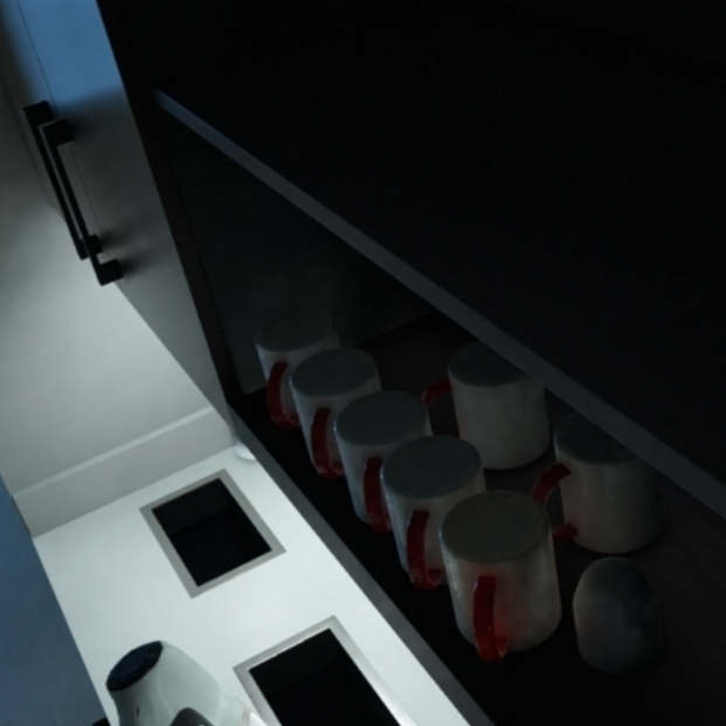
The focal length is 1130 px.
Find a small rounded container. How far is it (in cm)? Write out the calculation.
Position in the image: (603, 601)
Opposite edges: (611, 557), (621, 674)
Apparent span = √((621 - 611)² + (674 - 557)²) = 117 px
Real span ≈ 8.5 cm
Depth = focal length × real span / apparent span = 1130 × 8.5 / 117 = 82.1 cm
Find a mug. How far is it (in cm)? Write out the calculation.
Position in the image: (475, 541)
Opposite edges: (486, 491), (519, 652)
Apparent span = √((519 - 486)² + (652 - 491)²) = 164 px
Real span ≈ 12.3 cm
Depth = focal length × real span / apparent span = 1130 × 12.3 / 164 = 84.8 cm
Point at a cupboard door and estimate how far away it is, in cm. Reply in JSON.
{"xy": [145, 261], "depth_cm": 131.2}
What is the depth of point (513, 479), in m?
1.02
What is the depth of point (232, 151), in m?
0.88
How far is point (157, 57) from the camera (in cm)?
102.5
